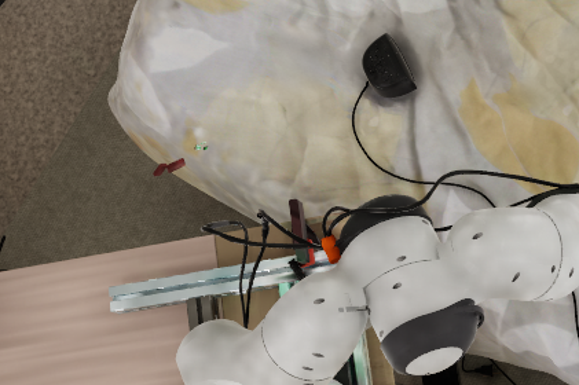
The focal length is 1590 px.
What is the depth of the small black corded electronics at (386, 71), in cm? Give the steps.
Real size ~ 9.7 cm
Edge pixels: (372, 42), (399, 96)
Size in pixels = sqrt((399 - 372)**2 + (96 - 42)**2) = 60 px
Depth = focal length * real size / size in pixels = 1590 * 9.7 / 60 = 257.0 cm
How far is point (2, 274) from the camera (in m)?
2.582
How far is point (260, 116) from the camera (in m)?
2.608
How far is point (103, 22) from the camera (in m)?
3.482
